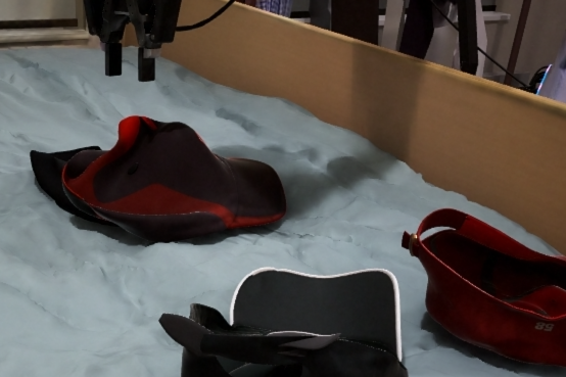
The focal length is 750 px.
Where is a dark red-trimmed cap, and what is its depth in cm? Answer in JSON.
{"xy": [114, 184], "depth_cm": 90.9}
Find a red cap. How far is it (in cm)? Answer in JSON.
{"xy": [488, 312], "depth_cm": 64.3}
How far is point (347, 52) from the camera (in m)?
1.112
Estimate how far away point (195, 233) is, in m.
0.857
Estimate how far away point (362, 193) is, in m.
0.995
